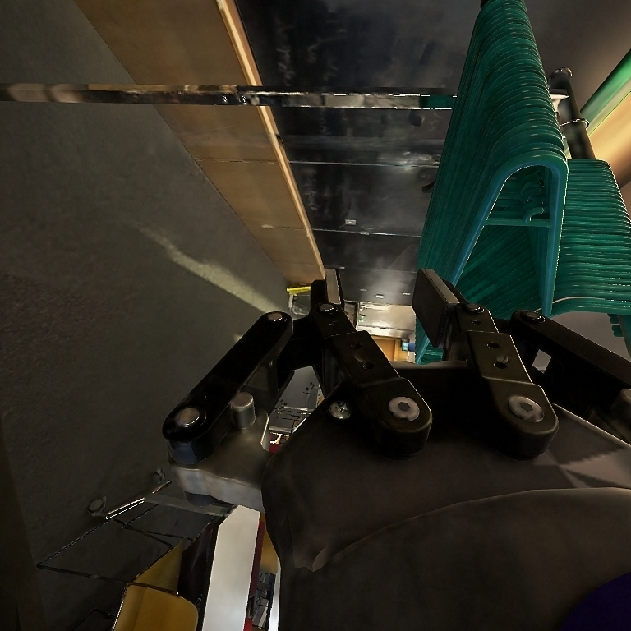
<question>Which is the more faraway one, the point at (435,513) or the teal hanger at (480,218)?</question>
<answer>It's the teal hanger at (480,218).</answer>
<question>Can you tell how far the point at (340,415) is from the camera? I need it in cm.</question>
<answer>Its depth is about 7.9 centimetres.</answer>
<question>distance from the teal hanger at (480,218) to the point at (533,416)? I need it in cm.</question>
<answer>Looks like 23.7 centimetres.</answer>
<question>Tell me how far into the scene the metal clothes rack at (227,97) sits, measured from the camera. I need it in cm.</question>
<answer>The metal clothes rack at (227,97) sits about 63.7 centimetres away.</answer>
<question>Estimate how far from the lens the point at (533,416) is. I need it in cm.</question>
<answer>Roughly 6.7 centimetres.</answer>
